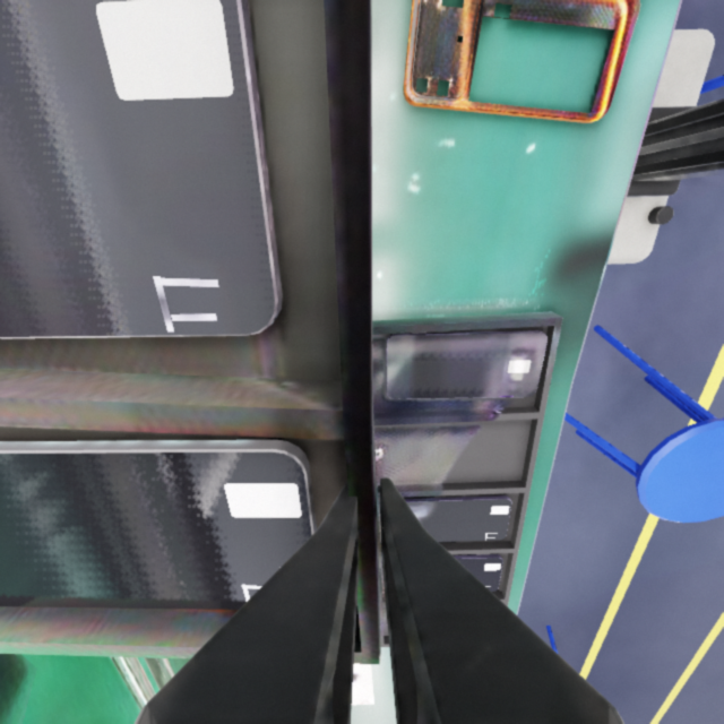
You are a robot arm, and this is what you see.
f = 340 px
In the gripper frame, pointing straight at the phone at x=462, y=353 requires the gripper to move down.
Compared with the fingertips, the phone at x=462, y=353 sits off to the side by 10.0cm to the right.
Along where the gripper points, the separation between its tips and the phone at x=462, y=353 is 24.0cm.
